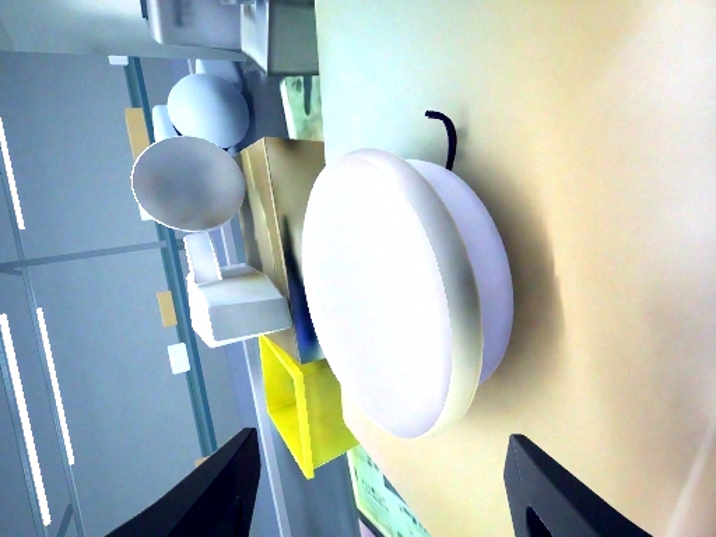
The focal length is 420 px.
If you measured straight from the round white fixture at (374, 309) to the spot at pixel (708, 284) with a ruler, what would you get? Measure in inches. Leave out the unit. 3.8
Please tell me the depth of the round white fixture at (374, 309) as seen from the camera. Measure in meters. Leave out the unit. 0.156
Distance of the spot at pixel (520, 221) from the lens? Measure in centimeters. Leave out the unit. 14.1
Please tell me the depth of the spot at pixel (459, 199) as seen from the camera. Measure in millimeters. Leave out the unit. 146
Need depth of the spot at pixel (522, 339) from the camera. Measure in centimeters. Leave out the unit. 15.0
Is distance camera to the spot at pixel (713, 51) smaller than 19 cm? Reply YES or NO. YES.
